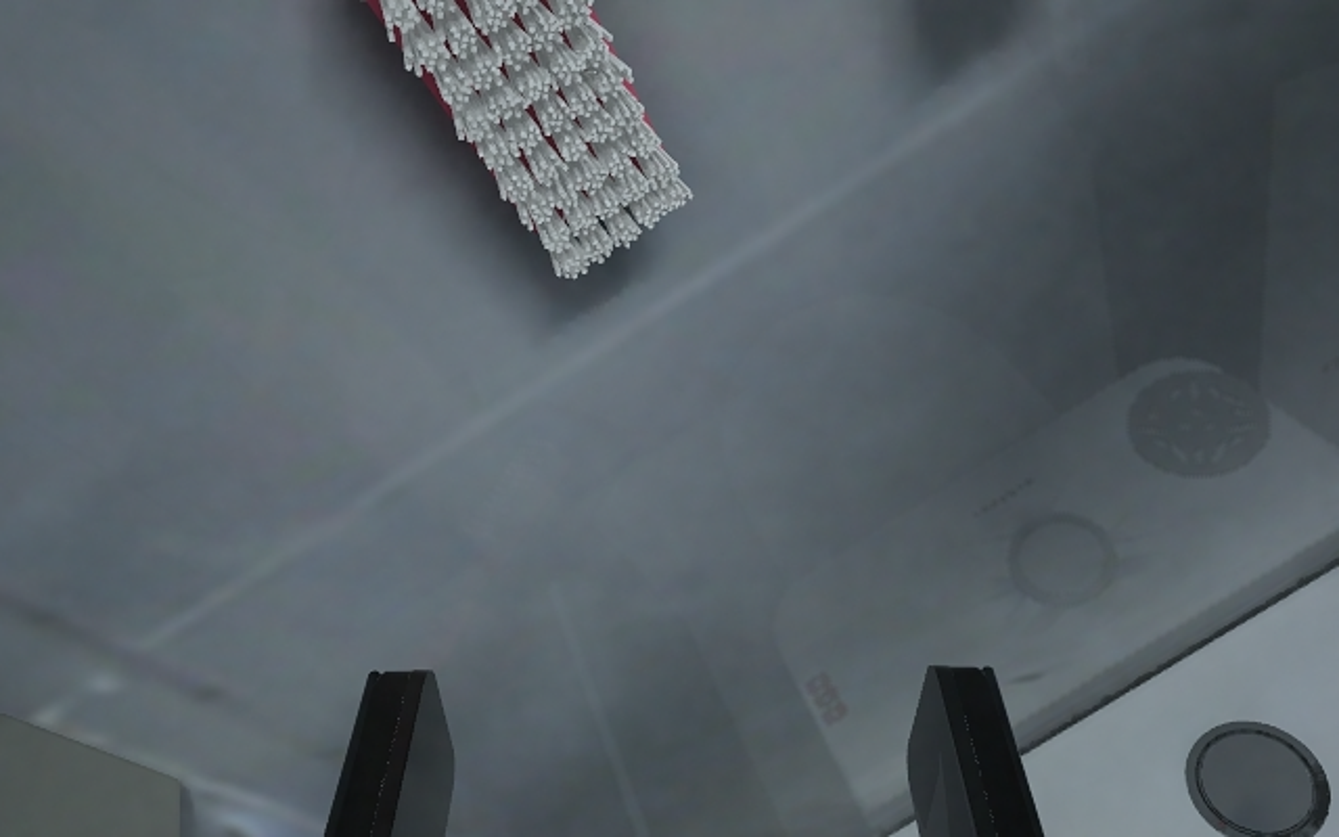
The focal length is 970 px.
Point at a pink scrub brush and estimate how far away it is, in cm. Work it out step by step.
Pixel: (574, 84)
Endpoints: (469, 144), (612, 39)
Size in pixels = sqrt((612 - 469)^2 + (144 - 39)^2) = 177 px
Actual size: about 3.6 cm
Distance from the camera = focal length * actual size / size in pixels = 970 * 3.6 / 177 = 19.7 cm
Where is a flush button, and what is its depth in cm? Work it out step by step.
Pixel: (1250, 775)
Endpoints: (1242, 828), (1271, 739)
Size in pixels = sqrt((1271 - 1242)^2 + (828 - 739)^2) = 94 px
Actual size: about 5.0 cm
Distance from the camera = focal length * actual size / size in pixels = 970 * 5.0 / 94 = 51.6 cm
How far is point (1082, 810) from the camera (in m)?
0.538
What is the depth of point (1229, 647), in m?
0.554
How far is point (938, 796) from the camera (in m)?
0.107
